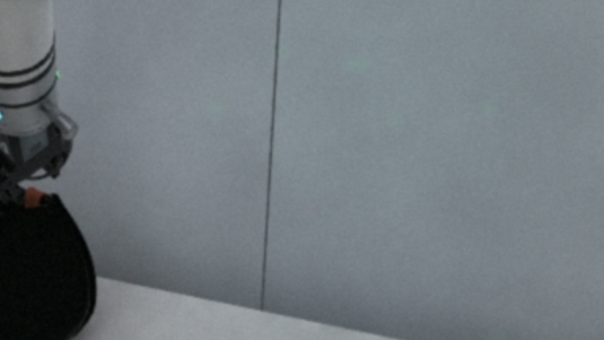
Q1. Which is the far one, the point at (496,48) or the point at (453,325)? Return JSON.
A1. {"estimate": "point at (453,325)"}

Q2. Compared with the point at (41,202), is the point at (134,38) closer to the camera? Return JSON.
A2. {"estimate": false}

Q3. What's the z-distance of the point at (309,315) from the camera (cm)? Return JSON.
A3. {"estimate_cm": 70.0}

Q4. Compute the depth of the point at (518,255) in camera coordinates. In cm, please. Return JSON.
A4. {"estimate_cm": 61.9}

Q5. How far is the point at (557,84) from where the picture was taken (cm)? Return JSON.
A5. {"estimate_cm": 56.4}

